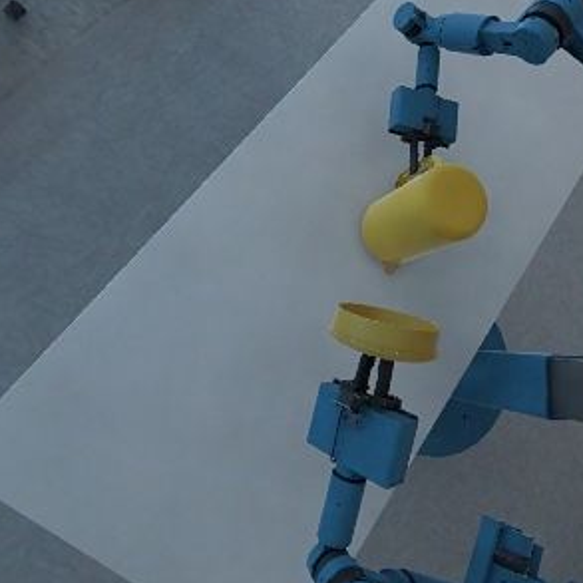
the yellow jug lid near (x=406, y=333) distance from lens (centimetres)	56
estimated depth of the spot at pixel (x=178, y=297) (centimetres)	94
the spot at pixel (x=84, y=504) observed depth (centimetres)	88
